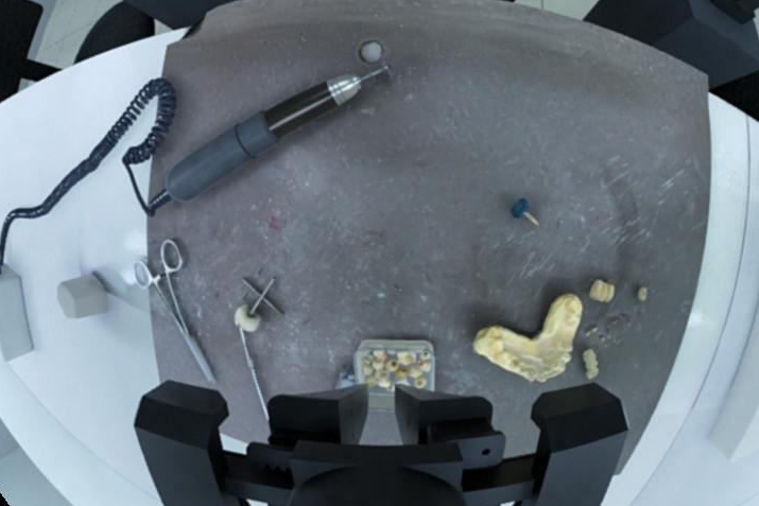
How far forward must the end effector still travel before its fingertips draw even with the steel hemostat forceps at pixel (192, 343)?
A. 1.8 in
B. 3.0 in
A. 1.8 in
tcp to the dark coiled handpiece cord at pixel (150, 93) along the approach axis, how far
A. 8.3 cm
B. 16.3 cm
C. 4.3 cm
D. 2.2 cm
D. 2.2 cm
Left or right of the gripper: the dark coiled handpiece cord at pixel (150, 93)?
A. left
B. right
A. left
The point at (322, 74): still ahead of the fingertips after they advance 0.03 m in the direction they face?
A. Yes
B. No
B. No
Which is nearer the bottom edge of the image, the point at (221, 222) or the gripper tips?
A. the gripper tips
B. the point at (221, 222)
A. the gripper tips
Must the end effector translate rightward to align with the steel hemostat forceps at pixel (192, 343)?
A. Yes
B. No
B. No
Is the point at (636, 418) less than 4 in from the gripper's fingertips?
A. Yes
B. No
B. No
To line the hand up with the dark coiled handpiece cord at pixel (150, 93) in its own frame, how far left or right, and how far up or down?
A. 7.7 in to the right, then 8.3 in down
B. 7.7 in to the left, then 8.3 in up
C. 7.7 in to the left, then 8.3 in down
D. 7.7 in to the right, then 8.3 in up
B. 7.7 in to the left, then 8.3 in up
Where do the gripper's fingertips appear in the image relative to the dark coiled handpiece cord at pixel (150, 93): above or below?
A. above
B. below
B. below
